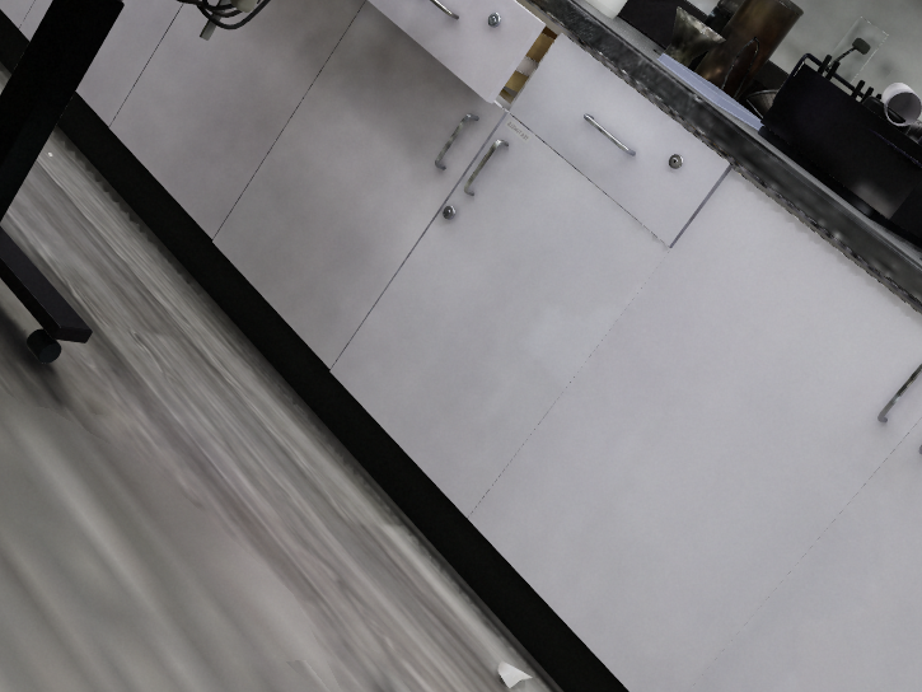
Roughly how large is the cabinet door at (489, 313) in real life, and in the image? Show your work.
Real size ≈ 55.8 cm
Opposite edges: (394, 440), (589, 180)
Size in the image = √((589 − 394)² + (440 − 180)²) = 325 px
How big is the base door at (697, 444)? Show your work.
Real size ≈ 70.9 cm
Opposite edges: (556, 612), (853, 262)
Size in the image = √((853 − 556)² + (612 − 262)²) = 459 px
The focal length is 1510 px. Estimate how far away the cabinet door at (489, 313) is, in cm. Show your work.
Depth = focal length × real size ÷ size in the image = 1510 × 55.8 ÷ 325 = 259.3 cm
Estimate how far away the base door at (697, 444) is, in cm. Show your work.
Depth = focal length × real size ÷ size in the image = 1510 × 70.9 ÷ 459 = 233.2 cm
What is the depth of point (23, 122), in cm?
229.3
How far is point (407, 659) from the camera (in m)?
2.229
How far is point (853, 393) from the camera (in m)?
2.160
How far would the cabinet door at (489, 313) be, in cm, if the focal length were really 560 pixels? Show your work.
Depth = focal length × real size ÷ size in the image = 560 × 55.8 ÷ 325 = 96.1 cm
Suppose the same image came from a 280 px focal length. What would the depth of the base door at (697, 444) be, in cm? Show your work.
Depth = focal length × real size ÷ size in the image = 280 × 70.9 ÷ 459 = 43.3 cm
